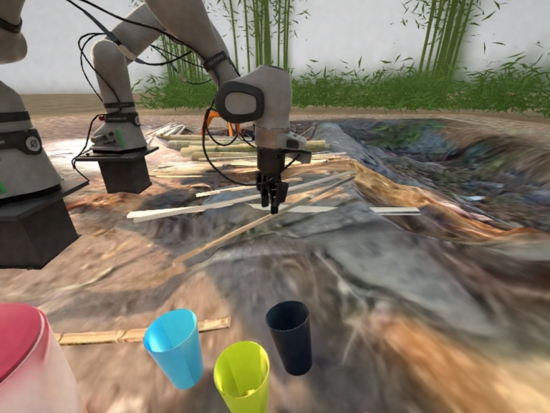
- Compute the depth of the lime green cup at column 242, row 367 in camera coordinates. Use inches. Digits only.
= 14.0
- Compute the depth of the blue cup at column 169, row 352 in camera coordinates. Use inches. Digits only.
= 13.0
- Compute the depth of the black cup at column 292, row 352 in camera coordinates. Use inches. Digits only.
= 14.7
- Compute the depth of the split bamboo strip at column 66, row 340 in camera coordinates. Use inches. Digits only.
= 17.5
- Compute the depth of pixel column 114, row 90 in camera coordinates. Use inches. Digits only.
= 37.3
